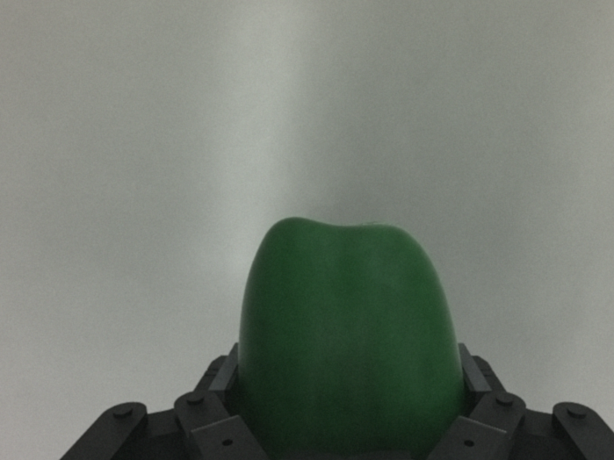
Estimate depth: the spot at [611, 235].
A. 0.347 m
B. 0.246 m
B

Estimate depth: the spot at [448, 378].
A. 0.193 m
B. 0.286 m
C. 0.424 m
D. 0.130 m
D

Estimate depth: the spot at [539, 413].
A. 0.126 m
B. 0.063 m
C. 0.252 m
A

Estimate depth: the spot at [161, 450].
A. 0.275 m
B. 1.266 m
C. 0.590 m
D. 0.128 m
D

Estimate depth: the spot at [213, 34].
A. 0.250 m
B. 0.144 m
A

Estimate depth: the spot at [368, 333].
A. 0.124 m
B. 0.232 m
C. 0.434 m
A

